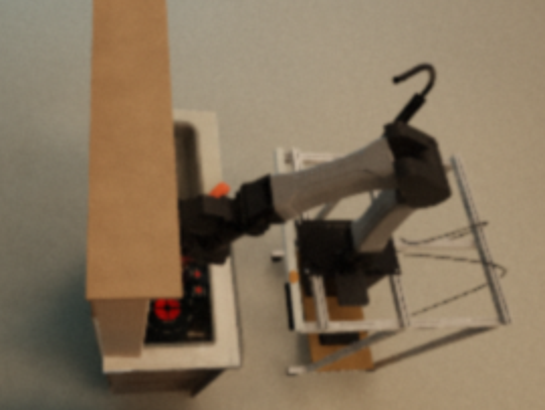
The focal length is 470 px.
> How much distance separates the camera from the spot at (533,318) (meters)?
2.07 m
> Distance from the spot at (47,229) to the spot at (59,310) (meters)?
0.32 m
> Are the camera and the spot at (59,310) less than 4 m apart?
yes
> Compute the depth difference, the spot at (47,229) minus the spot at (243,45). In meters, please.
-0.72 m
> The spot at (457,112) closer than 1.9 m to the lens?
no
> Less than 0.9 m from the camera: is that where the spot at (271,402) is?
no
